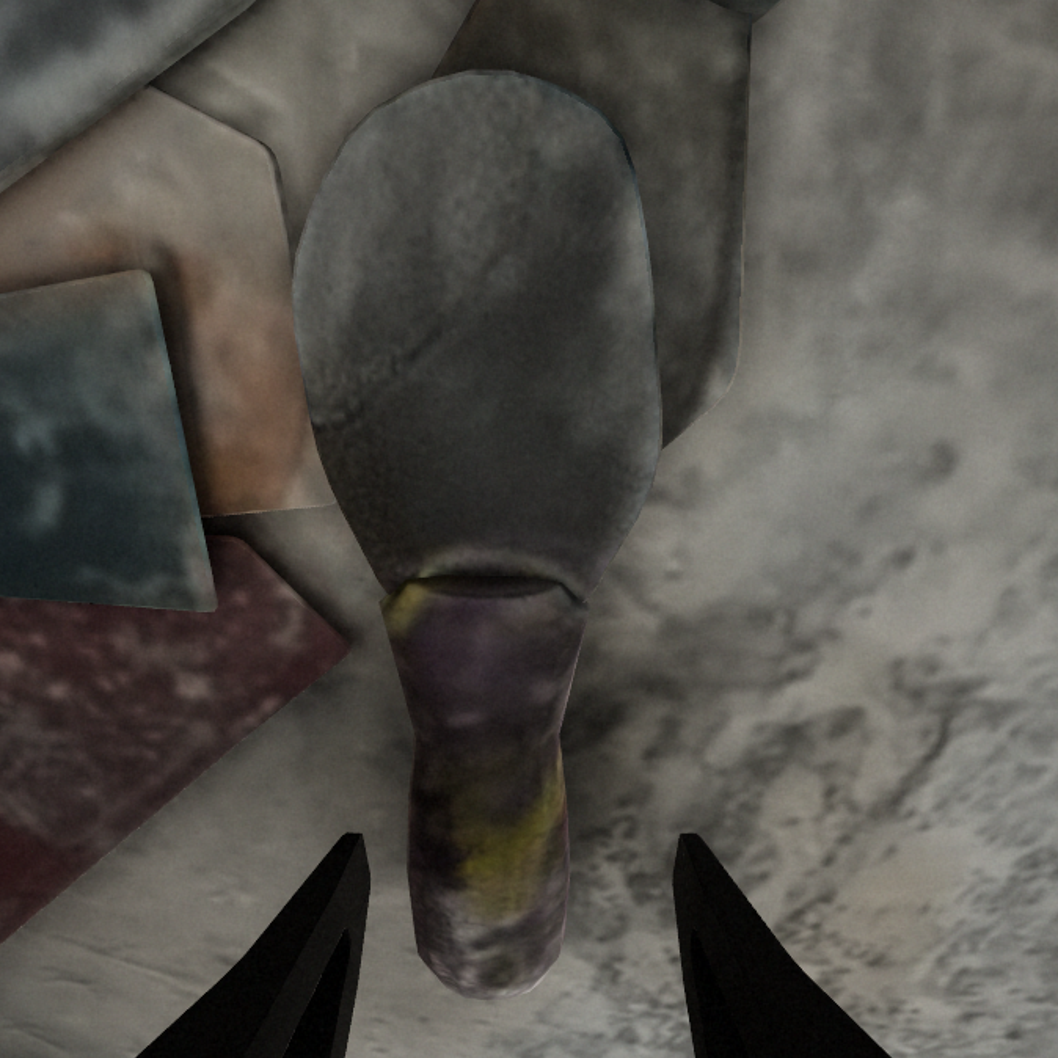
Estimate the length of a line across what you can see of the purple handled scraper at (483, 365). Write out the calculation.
Real size ≈ 13.8 cm
Opposite edges: (436, 78), (569, 879)
Size in the image = sqrt((569 - 436)^2 + (879 - 78)^2) = 812 px
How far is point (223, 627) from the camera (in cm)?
13.0
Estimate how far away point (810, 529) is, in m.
0.128
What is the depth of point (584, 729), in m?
0.149
